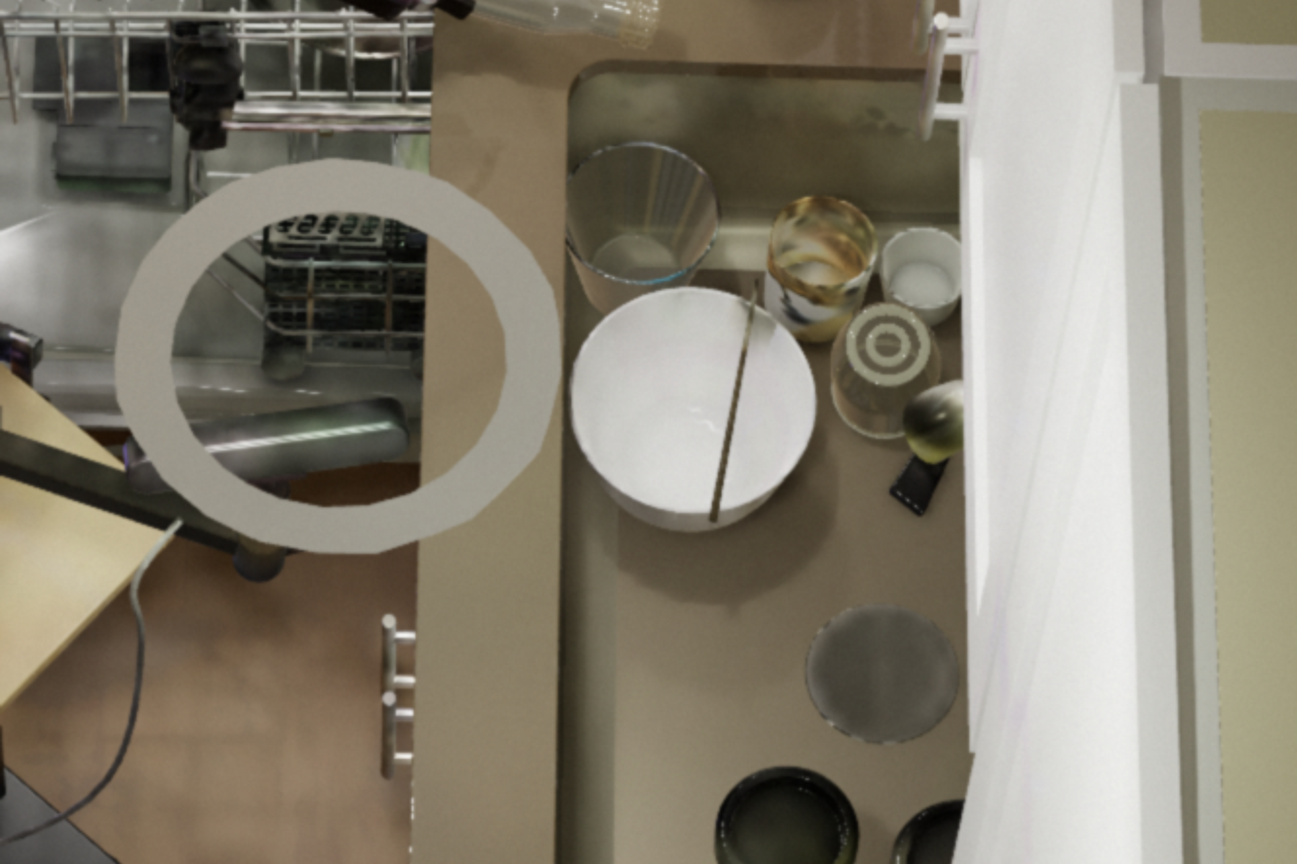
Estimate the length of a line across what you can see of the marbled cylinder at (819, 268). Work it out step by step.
True span ≈ 7.6 cm
Endpoints: (766, 264), (871, 273)
Apparent span = √((871 − 766)² + (273 − 264)²) = 105 px
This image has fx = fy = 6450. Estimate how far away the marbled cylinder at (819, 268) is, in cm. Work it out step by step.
Depth = focal length × true span ÷ apparent span = 6450 × 7.6 ÷ 105 = 466.9 cm
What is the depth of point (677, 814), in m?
4.508
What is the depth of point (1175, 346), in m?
2.923
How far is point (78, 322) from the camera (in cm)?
522.4
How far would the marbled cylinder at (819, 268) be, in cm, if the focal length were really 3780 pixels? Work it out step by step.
Depth = focal length × true span ÷ apparent span = 3780 × 7.6 ÷ 105 = 273.6 cm
